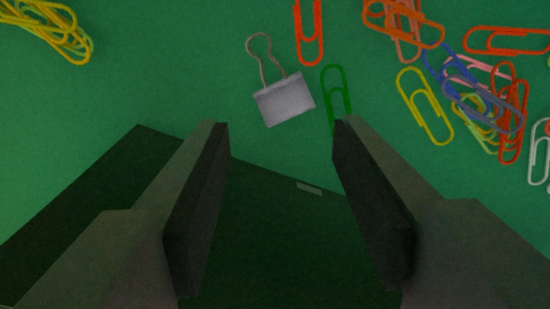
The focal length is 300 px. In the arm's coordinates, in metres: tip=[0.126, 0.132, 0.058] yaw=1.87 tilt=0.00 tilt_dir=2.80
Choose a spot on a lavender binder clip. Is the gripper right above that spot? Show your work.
Lavender binder clip: pixel (270, 100)
Where the gripper would land: (278, 118)
Gap right in the image ~ -0.002 m
Gap up in the image ~ 0.006 m
Image right, in the arm's axes = (cos(yaw), sin(yaw)) = (cos(1.87), sin(1.87)) = (-0.295, 0.956)
Image up, in the arm's axes = (-sin(yaw), cos(yaw)) = (-0.956, -0.295)
Move = gap right * image right + gap up * image up = -0.002 * (-0.295, 0.956) + 0.006 * (-0.956, -0.295) = (-0.005, -0.004) m
Goal = tip + move = (0.126, 0.132) + (-0.005, -0.004) = (0.121, 0.128) m
Length of the move = sqrt((-0.005)**2 + (-0.004)**2) = 0.006 m
Lined up (within 0.02 m)? 0.006 < 0.02, so yes
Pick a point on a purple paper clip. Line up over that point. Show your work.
Purple paper clip: pixel (478, 90)
Where the gripper would land: (278, 118)
Gap right in the image ~ 0.062 m
Gap up in the image ~ 0.008 m
Image right, in the arm's axes = (cos(yaw), sin(yaw)) = (cos(1.87), sin(1.87)) = (-0.295, 0.956)
Image up, in the arm's axes = (-sin(yaw), cos(yaw)) = (-0.956, -0.295)
Move = gap right * image right + gap up * image up = 0.062 * (-0.295, 0.956) + 0.008 * (-0.956, -0.295) = (-0.026, 0.057) m
Goal = tip + move = (0.126, 0.132) + (-0.026, 0.057) = (0.100, 0.189) m
Length of the move = sqrt((-0.026)**2 + 0.057**2) = 0.063 m
Already lined up (within 0.02 m)? 0.063 >= 0.02, so no
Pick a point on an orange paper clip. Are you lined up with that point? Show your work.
Orange paper clip: pixel (394, 33)
Where the gripper would land: (278, 118)
Gap right in the image ~ 0.034 m
Gap up in the image ~ 0.025 m
Image right, in the arm's axes = (cos(yaw), sin(yaw)) = (cos(1.87), sin(1.87)) = (-0.295, 0.956)
Image up, in the arm's axes = (-sin(yaw), cos(yaw)) = (-0.956, -0.295)
Move = gap right * image right + gap up * image up = 0.034 * (-0.295, 0.956) + 0.025 * (-0.956, -0.295) = (-0.034, 0.025) m
Goal = tip + move = (0.126, 0.132) + (-0.034, 0.025) = (0.092, 0.157) m
Length of the move = sqrt((-0.034)**2 + 0.025**2) = 0.042 m
Lined up (within 0.02 m)? 0.042 >= 0.02, so no
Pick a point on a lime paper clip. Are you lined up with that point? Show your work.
Lime paper clip: pixel (474, 129)
Where the gripper would land: (278, 118)
Gap right in the image ~ 0.066 m
Gap up in the image ~ -0.006 m
Image right, in the arm's axes = (cos(yaw), sin(yaw)) = (cos(1.87), sin(1.87)) = (-0.295, 0.956)
Image up, in the arm's axes = (-sin(yaw), cos(yaw)) = (-0.956, -0.295)
Move = gap right * image right + gap up * image up = 0.066 * (-0.295, 0.956) + (-0.006) * (-0.956, -0.295) = (-0.014, 0.065) m
Goal = tip + move = (0.126, 0.132) + (-0.014, 0.065) = (0.112, 0.197) m
Length of the move = sqrt((-0.014)**2 + 0.065**2) = 0.066 m
Lined up (within 0.02 m)? 0.066 >= 0.02, so no
